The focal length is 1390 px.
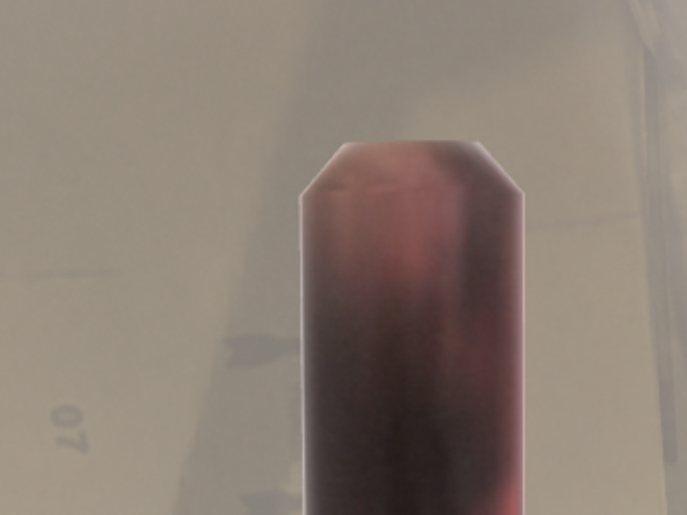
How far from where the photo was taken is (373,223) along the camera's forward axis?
76 mm

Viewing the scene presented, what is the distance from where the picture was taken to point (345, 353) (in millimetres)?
77

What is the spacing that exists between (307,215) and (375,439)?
1.3 centimetres

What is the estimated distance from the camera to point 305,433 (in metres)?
0.081

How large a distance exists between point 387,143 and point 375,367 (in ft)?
0.041

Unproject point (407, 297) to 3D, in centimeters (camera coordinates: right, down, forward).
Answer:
(0.3, 0.2, 7.6)

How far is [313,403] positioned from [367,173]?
0.045ft

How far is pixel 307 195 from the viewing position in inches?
3.14

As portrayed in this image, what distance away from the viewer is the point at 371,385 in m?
0.076

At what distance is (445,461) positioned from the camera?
3.00 inches

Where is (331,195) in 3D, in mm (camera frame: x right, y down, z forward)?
(-1, -3, 77)

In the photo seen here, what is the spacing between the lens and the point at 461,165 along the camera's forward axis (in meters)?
0.077

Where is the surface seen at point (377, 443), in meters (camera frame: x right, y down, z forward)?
(0.002, 0.010, 0.076)

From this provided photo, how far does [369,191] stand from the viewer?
0.250ft

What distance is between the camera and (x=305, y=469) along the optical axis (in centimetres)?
8.1
